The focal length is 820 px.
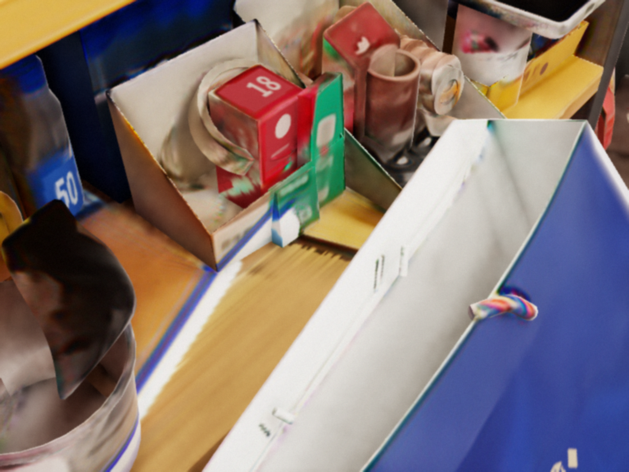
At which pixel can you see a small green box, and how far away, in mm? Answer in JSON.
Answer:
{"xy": [300, 204], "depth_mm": 510}

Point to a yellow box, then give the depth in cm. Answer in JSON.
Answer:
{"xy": [537, 72], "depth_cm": 62.6}

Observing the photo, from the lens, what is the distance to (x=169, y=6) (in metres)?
0.492

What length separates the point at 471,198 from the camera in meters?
0.419

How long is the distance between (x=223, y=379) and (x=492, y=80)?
0.957 feet

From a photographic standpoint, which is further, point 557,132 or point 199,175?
point 199,175

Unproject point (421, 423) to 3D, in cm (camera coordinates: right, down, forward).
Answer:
(3.6, 6.3, 27.4)

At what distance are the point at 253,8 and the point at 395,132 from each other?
0.128m

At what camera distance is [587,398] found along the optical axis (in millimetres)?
341

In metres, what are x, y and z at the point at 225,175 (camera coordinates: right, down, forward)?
(-0.057, -0.039, 0.526)

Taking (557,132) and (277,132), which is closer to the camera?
(557,132)

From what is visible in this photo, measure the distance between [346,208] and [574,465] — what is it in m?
0.250

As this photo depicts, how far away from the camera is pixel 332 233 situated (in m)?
0.523

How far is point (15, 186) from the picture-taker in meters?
0.509

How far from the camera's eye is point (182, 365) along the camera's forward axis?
0.451 metres

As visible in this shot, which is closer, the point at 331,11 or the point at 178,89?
the point at 178,89

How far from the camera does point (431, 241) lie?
40.2 centimetres

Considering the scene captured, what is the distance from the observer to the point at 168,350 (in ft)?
1.502

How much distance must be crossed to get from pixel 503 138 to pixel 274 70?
0.580 ft
